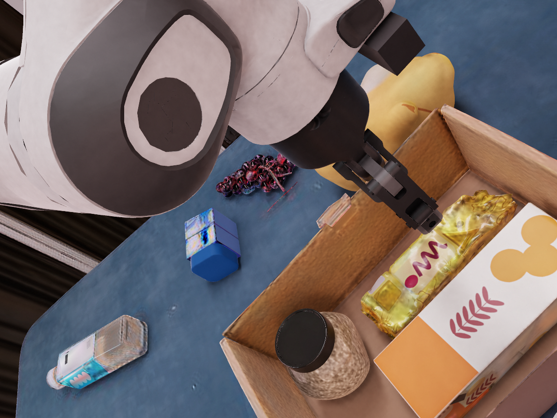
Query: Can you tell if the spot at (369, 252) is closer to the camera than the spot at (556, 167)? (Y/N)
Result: N
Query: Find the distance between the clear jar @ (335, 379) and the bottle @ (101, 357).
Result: Close to 44.5 cm.
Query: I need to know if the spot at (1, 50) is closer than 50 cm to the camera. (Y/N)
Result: N
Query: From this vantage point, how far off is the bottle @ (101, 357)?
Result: Close to 81.0 cm.
